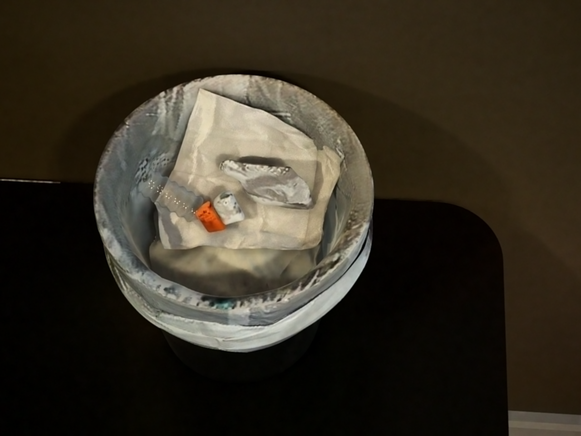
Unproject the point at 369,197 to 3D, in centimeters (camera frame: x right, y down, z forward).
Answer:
(7.8, -2.0, 123.3)

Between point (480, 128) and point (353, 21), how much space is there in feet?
0.764

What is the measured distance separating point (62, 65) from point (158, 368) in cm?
36.0

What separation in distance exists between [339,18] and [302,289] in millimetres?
294

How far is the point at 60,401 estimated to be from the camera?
4.650ft

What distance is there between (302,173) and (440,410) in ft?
1.066

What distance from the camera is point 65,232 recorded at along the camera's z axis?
5.031 feet

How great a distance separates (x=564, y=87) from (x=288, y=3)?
321mm

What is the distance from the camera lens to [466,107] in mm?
1397

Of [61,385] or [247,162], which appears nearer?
[247,162]

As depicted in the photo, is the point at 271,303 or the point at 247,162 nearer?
the point at 271,303

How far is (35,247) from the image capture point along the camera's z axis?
1522 millimetres

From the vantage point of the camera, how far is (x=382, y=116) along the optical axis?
4.666ft

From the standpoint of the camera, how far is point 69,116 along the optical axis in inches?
57.58

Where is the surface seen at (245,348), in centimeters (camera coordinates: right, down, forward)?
(-4.5, 13.0, 123.9)

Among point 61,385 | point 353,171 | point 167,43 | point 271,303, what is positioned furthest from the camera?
point 61,385

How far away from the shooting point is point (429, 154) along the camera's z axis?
1480 mm

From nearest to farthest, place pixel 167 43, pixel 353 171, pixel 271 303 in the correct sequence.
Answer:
pixel 271 303 → pixel 353 171 → pixel 167 43

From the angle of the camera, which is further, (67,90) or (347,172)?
(67,90)

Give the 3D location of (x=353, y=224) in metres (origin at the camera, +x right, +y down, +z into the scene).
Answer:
(0.061, 0.006, 1.220)

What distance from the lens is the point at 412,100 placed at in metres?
1.393

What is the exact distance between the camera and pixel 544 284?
173.1 centimetres

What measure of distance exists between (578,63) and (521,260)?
422mm
